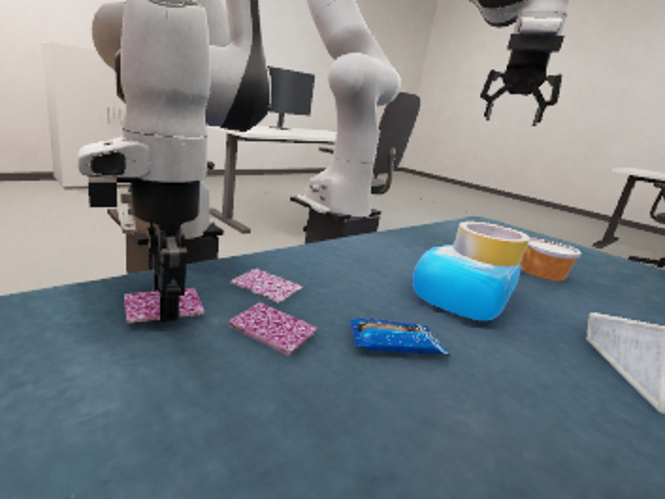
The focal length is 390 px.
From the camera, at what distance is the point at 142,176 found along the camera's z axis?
37.0 centimetres

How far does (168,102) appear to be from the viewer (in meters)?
0.356

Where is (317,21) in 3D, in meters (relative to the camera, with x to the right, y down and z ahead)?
(-0.041, -0.569, 0.961)

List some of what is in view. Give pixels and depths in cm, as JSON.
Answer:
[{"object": "pink patterned block", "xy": [281, 290], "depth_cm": 56.8}, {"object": "pink cards", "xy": [144, 305], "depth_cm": 45.6}, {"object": "tape roll", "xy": [503, 255], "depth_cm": 60.1}, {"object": "blue snack packet", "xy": [370, 338], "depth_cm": 46.7}, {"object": "blue pump bottle", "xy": [479, 285], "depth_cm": 56.2}, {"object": "orange container", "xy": [564, 266], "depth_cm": 79.4}]

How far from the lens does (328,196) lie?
1.034 m

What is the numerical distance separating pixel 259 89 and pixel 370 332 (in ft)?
1.056

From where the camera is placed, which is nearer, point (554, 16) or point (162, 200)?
point (162, 200)

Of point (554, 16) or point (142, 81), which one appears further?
point (554, 16)

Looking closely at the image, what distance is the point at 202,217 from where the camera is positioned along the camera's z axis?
735 millimetres

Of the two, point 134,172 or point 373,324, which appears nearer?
point 134,172

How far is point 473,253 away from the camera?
614mm

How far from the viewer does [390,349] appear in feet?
1.530

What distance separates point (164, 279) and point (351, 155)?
689 mm

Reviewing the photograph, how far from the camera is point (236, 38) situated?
455mm

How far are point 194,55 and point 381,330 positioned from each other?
14.36 inches

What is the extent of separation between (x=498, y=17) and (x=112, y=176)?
89.5 centimetres

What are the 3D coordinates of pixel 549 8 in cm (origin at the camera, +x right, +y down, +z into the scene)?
(41.2, -46.5, 79.4)

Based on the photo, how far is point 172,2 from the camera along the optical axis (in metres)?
0.335
